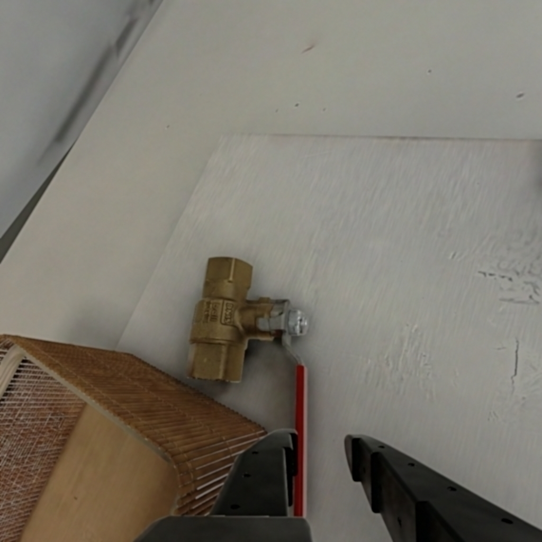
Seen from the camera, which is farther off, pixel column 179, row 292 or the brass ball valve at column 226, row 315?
Pixel column 179, row 292
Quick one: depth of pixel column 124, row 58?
38 centimeters
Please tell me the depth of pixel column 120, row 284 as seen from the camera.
23 centimeters
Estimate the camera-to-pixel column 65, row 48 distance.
32 centimeters
